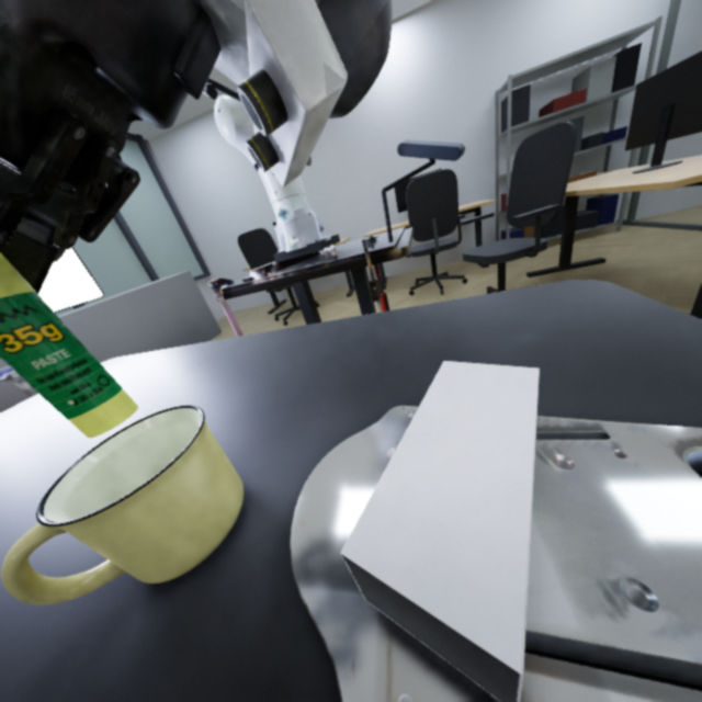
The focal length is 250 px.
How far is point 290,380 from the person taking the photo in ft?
1.280

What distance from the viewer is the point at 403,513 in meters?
0.114

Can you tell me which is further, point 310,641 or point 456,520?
point 310,641

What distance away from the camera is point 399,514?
4.49 inches

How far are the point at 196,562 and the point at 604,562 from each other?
0.236 meters

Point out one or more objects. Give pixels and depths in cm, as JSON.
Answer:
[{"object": "glue stick", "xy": [60, 380], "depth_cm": 14.1}, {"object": "yellow cup", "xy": [169, 512], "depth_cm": 15.8}]

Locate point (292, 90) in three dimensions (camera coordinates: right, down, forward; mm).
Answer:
(-22, -100, 97)

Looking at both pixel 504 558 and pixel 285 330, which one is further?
pixel 285 330

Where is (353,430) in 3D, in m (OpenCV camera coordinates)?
(0.003, 0.082, 0.261)

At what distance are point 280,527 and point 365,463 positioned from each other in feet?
0.261

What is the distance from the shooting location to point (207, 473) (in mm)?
179

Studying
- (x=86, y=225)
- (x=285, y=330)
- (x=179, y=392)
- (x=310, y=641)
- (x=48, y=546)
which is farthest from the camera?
(x=285, y=330)

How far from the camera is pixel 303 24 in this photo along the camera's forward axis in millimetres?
90

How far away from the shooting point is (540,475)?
158mm

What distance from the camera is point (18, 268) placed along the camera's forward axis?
0.142 meters

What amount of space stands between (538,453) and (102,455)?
314mm

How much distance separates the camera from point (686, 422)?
182 mm

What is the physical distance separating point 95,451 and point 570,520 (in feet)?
1.030
